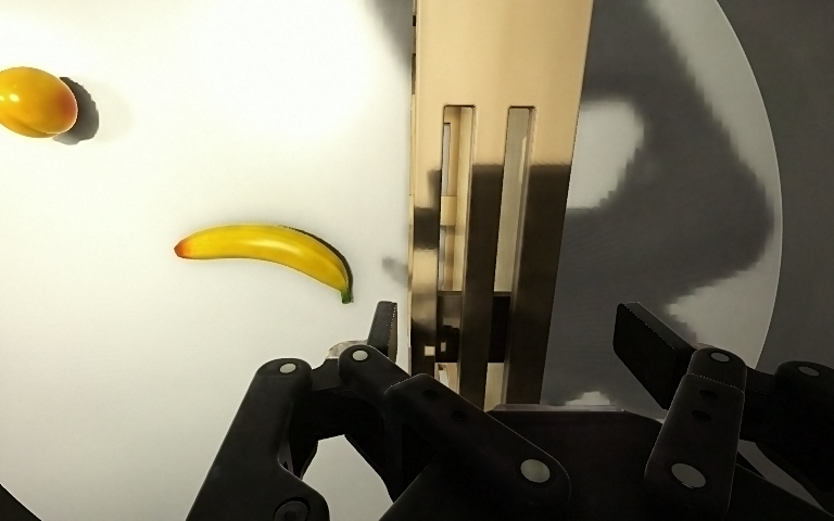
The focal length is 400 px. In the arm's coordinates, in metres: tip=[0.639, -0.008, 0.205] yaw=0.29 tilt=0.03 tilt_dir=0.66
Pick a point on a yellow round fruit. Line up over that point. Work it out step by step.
Yellow round fruit: pixel (30, 98)
Spot straight below the gripper: (446, 205)
Error right in the image: about -0.352 m
Error up in the image: about 0.099 m
Image right, in the arm's axes = (cos(yaw), sin(yaw)) = (cos(0.29), sin(0.29)) = (0.958, 0.286)
Image up, in the arm's axes = (-sin(yaw), cos(yaw)) = (-0.286, 0.958)
Move = error right * image right + error up * image up = -0.352 * (0.958, 0.286) + 0.099 * (-0.286, 0.958) = (-0.366, -0.006) m
Target = tip + move = (0.639, -0.008) + (-0.366, -0.006) = (0.273, -0.014) m
Distance to move = sqrt((-0.366)^2 + (-0.006)^2) = 0.366 m
Lined up to begin with (within 0.02 m)? 0.366 >= 0.02, so no
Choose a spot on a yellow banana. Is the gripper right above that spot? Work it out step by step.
Yellow banana: pixel (214, 239)
Spot straight below the gripper: (446, 205)
Error right in the image: about -0.228 m
Error up in the image: about -0.029 m
Image right, in the arm's axes = (cos(yaw), sin(yaw)) = (cos(0.29), sin(0.29)) = (0.958, 0.286)
Image up, in the arm's axes = (-sin(yaw), cos(yaw)) = (-0.286, 0.958)
Move = error right * image right + error up * image up = -0.228 * (0.958, 0.286) + (-0.029) * (-0.286, 0.958) = (-0.210, -0.093) m
Target = tip + move = (0.639, -0.008) + (-0.210, -0.093) = (0.429, -0.101) m
Distance to move = sqrt((-0.210)^2 + (-0.093)^2) = 0.230 m
Lined up (within 0.02 m)? 0.230 >= 0.02, so no
